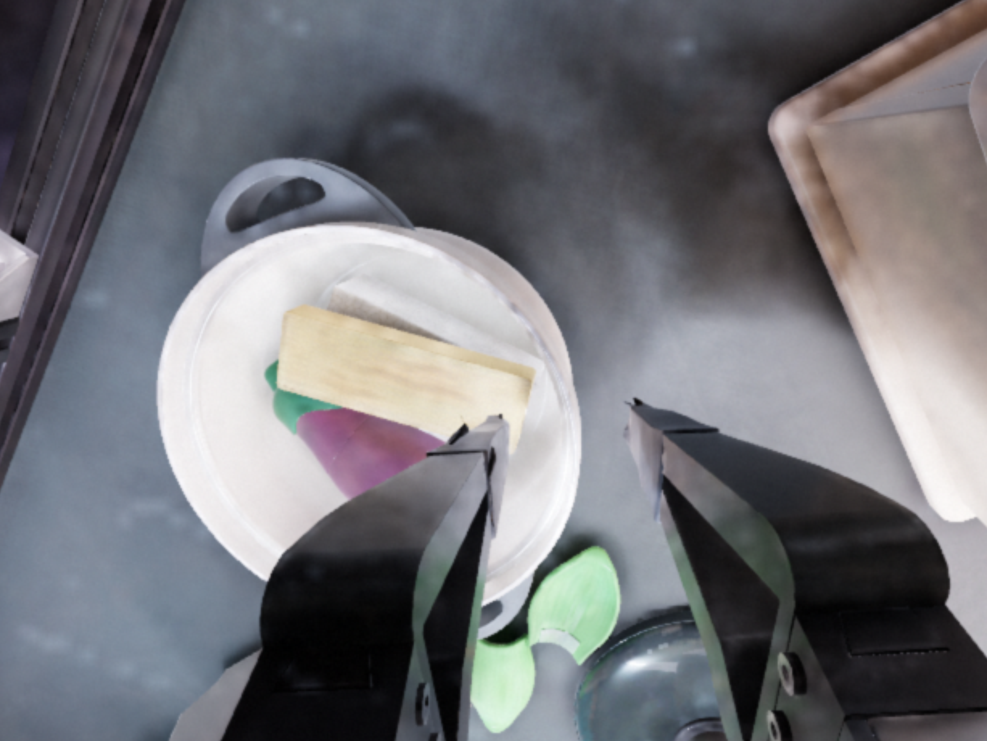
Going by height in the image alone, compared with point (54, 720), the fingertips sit higher.
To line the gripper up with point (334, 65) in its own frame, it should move 70 mm left and 82 mm up.
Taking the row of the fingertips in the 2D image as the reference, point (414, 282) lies above it.
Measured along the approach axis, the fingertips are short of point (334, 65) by 74 mm.
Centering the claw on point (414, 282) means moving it 49 mm left and 17 mm up.
